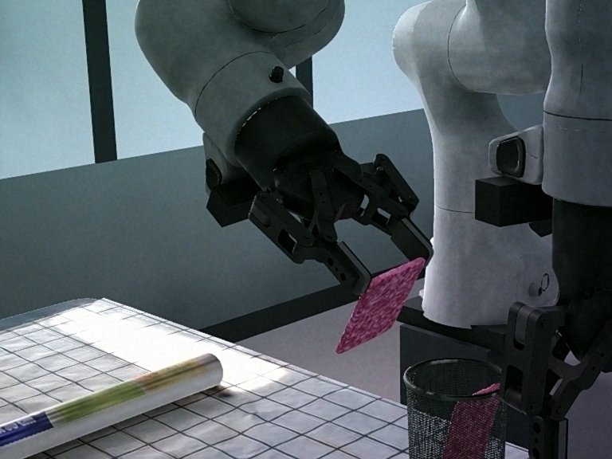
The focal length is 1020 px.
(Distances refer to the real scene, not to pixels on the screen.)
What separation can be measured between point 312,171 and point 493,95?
531 millimetres

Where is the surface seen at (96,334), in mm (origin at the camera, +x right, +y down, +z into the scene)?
(-267, 133, 1294)

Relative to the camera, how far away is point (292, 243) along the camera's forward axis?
769 mm

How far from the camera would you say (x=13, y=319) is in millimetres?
1365

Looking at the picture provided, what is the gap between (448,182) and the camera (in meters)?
1.216

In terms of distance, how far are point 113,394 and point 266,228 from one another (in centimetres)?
33.9

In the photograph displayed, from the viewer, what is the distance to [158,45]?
86.2cm

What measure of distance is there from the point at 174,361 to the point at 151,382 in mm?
146

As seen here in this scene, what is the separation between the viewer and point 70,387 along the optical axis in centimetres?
112.4

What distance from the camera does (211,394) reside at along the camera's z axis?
1093mm

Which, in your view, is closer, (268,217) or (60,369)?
(268,217)

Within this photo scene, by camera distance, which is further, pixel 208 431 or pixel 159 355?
pixel 159 355

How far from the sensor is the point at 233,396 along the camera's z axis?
1086 millimetres

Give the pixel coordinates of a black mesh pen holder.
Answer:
(479,397)

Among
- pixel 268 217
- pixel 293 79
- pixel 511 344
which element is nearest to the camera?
pixel 511 344

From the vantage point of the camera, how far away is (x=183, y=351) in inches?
48.15

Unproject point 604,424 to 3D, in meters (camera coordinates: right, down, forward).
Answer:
(0.326, 0.213, 1.109)

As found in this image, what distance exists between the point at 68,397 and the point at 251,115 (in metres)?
0.449
